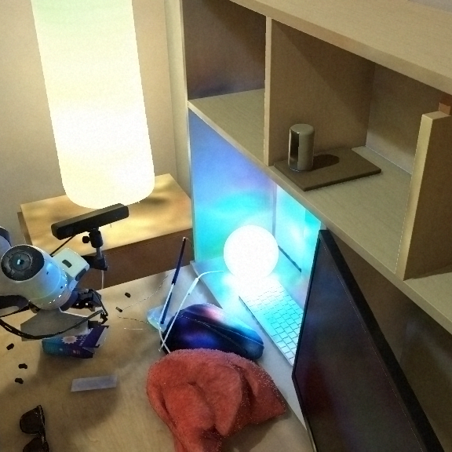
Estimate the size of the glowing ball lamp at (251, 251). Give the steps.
Real size ≈ 14.2 cm
Endpoints: (251, 225), (251, 280)
Size in the image = 280 - 225 = 55 px
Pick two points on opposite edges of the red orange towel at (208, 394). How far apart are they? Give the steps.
Real size ≈ 21.8 cm
Endpoints: (162, 419), (259, 367)
Size in the image = √((259 - 162)² + (419 - 367)²) = 110 px
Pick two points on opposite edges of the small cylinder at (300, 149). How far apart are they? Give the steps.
Real size ≈ 8.1 cm
Endpoints: (299, 170), (302, 124)
Size in the image = √((302 - 299)² + (170 - 124)²) = 46 px
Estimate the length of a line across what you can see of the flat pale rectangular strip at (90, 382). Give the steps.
Real size ≈ 9.4 cm
Endpoints: (72, 385), (116, 380)
Size in the image = √((116 - 72)² + (385 - 380)²) = 44 px
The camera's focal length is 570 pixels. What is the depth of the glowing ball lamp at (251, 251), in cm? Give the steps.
Depth = focal length · real size / size in the image = 570 · 14.2 / 55 = 147.2 cm
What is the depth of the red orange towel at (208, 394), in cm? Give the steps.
Depth = focal length · real size / size in the image = 570 · 21.8 / 110 = 113.0 cm
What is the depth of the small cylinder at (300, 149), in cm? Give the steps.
Depth = focal length · real size / size in the image = 570 · 8.1 / 46 = 100.4 cm
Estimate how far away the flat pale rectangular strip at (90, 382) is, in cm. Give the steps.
Depth = focal length · real size / size in the image = 570 · 9.4 / 44 = 121.8 cm
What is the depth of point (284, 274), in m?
1.553
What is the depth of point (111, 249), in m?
1.757
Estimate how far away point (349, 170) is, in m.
1.017
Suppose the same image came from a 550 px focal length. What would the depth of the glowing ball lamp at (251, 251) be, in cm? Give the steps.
Depth = focal length · real size / size in the image = 550 · 14.2 / 55 = 142.0 cm
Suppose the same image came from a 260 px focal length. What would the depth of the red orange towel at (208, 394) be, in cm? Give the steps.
Depth = focal length · real size / size in the image = 260 · 21.8 / 110 = 51.5 cm
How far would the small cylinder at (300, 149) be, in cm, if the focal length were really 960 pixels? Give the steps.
Depth = focal length · real size / size in the image = 960 · 8.1 / 46 = 169.0 cm
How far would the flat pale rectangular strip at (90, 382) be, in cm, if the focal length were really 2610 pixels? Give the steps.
Depth = focal length · real size / size in the image = 2610 · 9.4 / 44 = 557.6 cm
